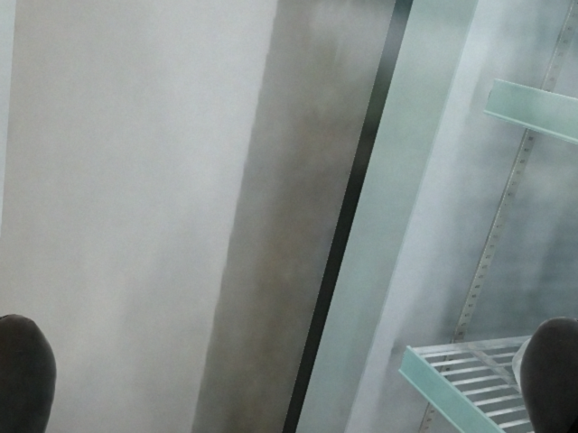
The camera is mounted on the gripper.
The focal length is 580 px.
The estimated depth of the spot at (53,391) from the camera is 5 inches.
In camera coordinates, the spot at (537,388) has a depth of 4 inches.
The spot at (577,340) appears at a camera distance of 4 inches.
